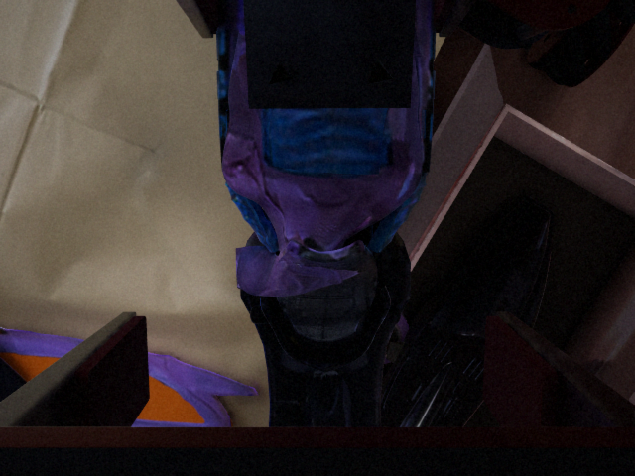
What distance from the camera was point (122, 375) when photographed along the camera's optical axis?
0.142 metres

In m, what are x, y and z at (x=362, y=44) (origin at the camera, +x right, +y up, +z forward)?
(0.007, 0.031, 0.098)

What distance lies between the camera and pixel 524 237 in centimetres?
42.8

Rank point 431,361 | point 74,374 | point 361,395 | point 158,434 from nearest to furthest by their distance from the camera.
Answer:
point 158,434, point 74,374, point 361,395, point 431,361

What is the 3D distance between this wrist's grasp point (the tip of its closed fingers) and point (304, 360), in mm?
44

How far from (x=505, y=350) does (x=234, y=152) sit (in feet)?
0.305

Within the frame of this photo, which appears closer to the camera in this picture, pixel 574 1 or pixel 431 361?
pixel 431 361

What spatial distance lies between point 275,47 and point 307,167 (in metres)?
0.066

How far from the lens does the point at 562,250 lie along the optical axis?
1.508ft

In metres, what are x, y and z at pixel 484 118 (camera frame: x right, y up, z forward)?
(0.085, 0.060, 0.310)

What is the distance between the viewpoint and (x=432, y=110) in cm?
18.4

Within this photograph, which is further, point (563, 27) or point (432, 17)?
point (563, 27)

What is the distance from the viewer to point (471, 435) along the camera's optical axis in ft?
0.244

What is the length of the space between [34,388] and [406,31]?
9.0 centimetres

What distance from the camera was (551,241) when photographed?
0.445 m

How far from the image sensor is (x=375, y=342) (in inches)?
8.38

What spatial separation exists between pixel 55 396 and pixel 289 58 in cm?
7.4

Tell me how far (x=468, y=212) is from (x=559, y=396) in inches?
13.57

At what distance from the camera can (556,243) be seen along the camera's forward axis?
0.459 metres

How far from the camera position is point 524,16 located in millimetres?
708

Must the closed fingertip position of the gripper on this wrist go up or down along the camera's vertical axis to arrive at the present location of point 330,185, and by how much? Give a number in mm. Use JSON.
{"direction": "up", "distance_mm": 46}

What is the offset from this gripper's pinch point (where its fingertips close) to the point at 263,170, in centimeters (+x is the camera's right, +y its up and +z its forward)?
(-1.5, 5.1, 0.9)

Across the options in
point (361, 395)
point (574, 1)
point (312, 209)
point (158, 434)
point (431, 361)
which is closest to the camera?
point (158, 434)

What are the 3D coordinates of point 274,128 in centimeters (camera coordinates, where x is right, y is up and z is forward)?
(-1.2, 2.9, 16.5)

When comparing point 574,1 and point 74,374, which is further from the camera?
point 574,1

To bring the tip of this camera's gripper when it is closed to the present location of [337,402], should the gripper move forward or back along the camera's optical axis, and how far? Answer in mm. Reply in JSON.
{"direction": "forward", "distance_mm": 48}

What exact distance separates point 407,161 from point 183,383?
0.834ft
